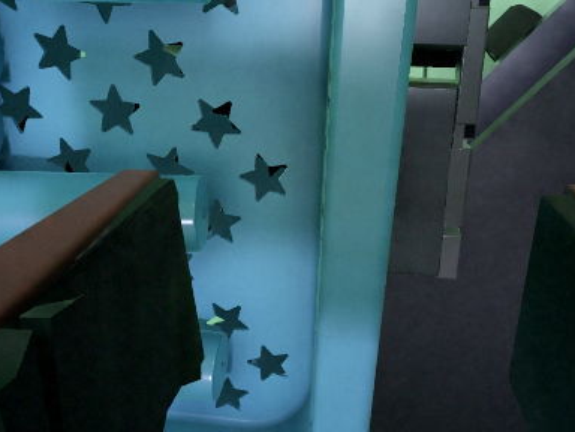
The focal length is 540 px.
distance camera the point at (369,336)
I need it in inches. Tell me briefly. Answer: It's about 4.1 in away.
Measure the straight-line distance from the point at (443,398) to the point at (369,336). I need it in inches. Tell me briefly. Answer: Looks like 9.0 in.
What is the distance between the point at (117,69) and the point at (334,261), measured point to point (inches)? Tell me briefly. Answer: I get 2.7 in.
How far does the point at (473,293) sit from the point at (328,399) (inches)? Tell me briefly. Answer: 7.4 in or so.
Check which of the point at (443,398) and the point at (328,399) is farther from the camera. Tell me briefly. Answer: The point at (443,398) is the more distant one.
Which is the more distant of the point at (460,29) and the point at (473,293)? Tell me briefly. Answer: The point at (473,293), by depth.
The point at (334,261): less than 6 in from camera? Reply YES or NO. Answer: YES
